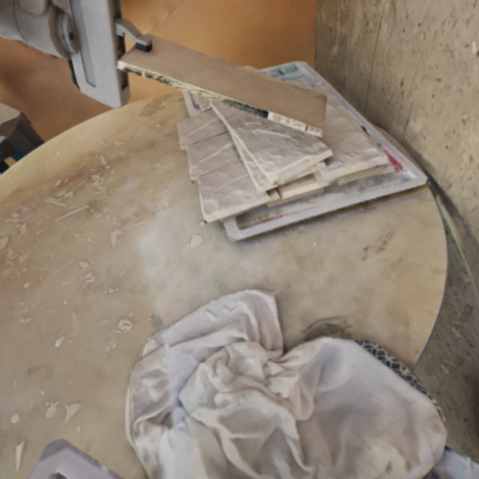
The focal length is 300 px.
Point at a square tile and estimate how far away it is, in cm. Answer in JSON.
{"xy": [224, 194], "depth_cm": 47.7}
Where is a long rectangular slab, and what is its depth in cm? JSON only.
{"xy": [278, 101], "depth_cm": 43.8}
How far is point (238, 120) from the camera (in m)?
0.547
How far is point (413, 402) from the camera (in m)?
0.285
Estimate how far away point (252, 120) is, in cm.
53.6
